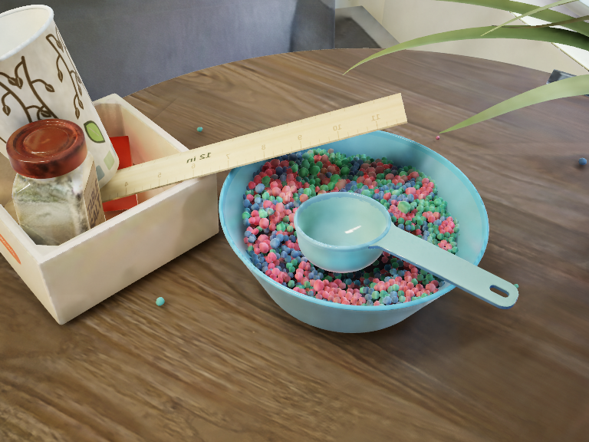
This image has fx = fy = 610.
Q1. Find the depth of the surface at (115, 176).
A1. approximately 17.2 in

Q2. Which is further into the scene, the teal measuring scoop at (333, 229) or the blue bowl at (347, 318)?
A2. the teal measuring scoop

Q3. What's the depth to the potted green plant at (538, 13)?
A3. approximately 16.3 in

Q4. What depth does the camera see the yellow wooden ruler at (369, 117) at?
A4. approximately 15.5 in

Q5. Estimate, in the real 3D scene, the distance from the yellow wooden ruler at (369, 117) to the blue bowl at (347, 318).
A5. approximately 5.2 in

